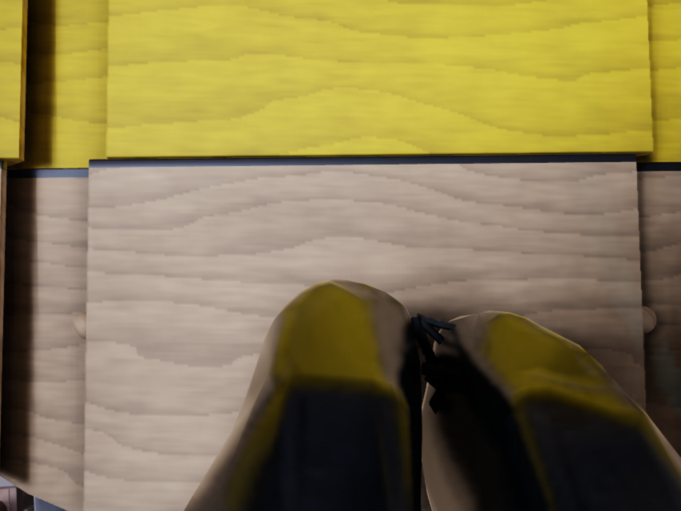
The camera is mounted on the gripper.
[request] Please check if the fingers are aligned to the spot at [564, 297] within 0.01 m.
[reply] No
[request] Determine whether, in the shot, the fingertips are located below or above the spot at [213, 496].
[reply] The fingertips appear above the spot at [213, 496] in the shot.
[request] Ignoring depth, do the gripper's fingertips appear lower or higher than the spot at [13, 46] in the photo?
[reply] The gripper's fingertips are lower in the photo.
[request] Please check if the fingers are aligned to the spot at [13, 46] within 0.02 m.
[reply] No
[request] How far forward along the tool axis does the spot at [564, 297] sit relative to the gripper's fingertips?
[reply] About 0.9 in along the axis.
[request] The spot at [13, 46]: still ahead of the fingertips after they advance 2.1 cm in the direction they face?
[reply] Yes
